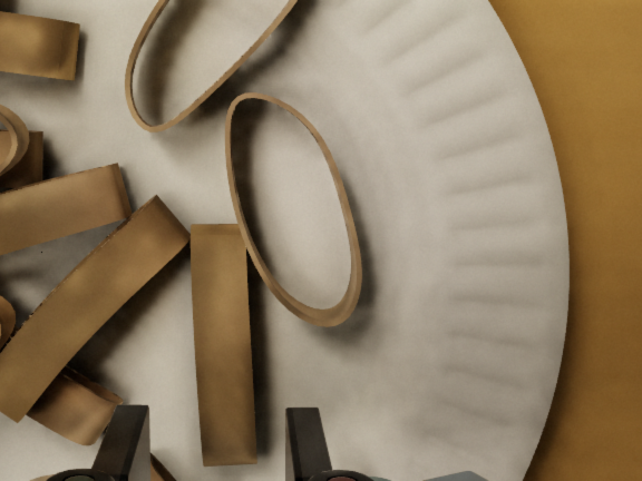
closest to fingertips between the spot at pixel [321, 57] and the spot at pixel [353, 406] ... the spot at pixel [353, 406]
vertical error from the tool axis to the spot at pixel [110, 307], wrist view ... 0.027 metres up
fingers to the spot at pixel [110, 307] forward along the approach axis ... 0.019 metres
